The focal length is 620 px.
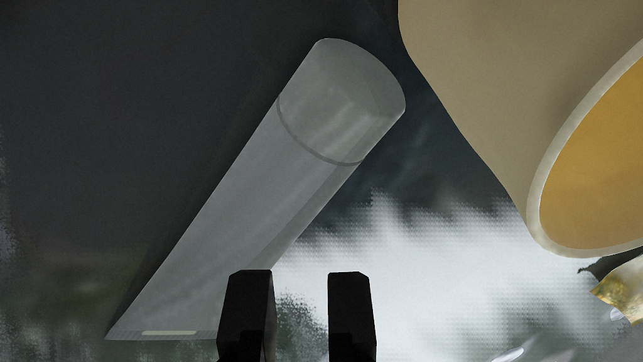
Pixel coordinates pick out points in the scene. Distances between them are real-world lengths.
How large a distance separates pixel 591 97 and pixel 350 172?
0.086m

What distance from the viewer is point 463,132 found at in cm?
17.1

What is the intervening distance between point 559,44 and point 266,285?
7.6 centimetres

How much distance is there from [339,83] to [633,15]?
0.246 ft

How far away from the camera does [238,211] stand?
0.200 metres

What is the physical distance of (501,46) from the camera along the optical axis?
13.9cm

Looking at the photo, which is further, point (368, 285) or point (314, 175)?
point (314, 175)

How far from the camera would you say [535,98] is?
130 millimetres

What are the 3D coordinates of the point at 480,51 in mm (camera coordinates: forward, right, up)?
(145, 37, 31)

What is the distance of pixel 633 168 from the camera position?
18.8 cm

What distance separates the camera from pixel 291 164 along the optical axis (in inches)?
7.19

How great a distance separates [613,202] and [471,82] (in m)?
0.067

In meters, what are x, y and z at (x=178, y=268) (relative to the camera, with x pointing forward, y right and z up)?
(0.224, -0.052, -0.032)

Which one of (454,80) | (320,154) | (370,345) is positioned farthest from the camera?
(320,154)

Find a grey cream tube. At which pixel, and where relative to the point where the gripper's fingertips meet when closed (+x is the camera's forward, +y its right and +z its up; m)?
(238, 230), offset (0.073, -0.023, 0.006)

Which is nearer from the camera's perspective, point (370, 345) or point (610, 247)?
point (370, 345)

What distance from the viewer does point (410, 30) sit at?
7.05 inches

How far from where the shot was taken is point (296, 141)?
17.8cm
